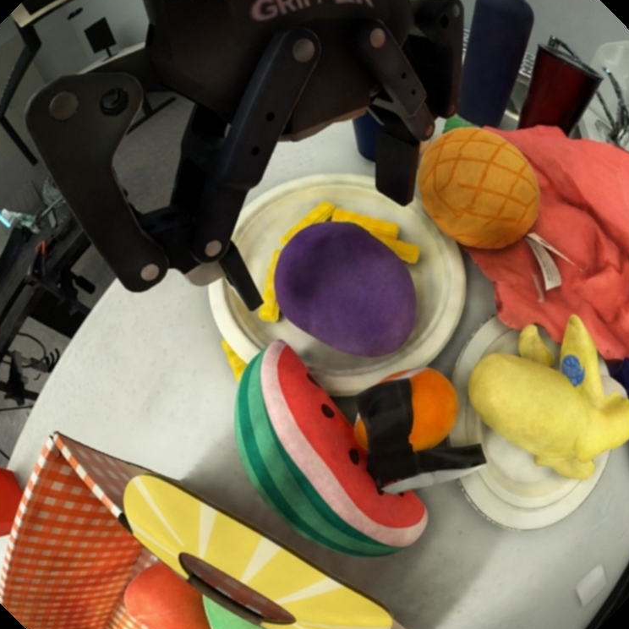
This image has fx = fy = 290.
What's the depth to the orange pineapple plushie at column 465, row 194, in cm? Tell me briefly.
Answer: Somewhere near 14.5 cm.
So how far is the dark blue bottle at column 489, row 47 from the yellow banana plushie at column 566, row 419, in cm? Tell me briefly.
Answer: Roughly 36.9 cm.
The orange fruit plushie at column 429, row 399: more than 30 cm from the lens or not? Yes or no?
Answer: No.
Tell me the distance from the viewpoint to the tumbler at column 565, row 101. I need it in cm. Tell me briefly.
Answer: Maybe 18.0 cm.
